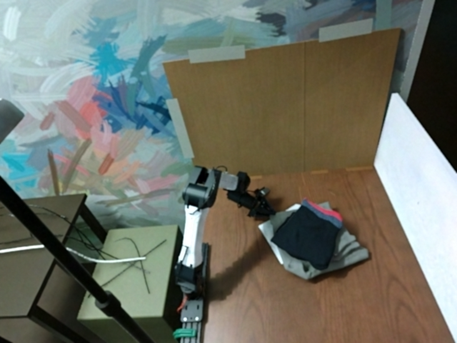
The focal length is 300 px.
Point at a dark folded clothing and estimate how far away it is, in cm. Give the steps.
Position in the image: (318, 234)
Opposite edges: (285, 220), (335, 245)
Span in pixels = √((335 - 285)² + (245 - 220)²) = 56 px
Actual span ≈ 20.1 cm
Distance = focal length × actual span / span in pixels = 300 × 20.1 / 56 = 107.7 cm
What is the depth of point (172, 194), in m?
1.626
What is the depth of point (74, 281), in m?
2.061
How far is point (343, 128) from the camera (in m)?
1.271
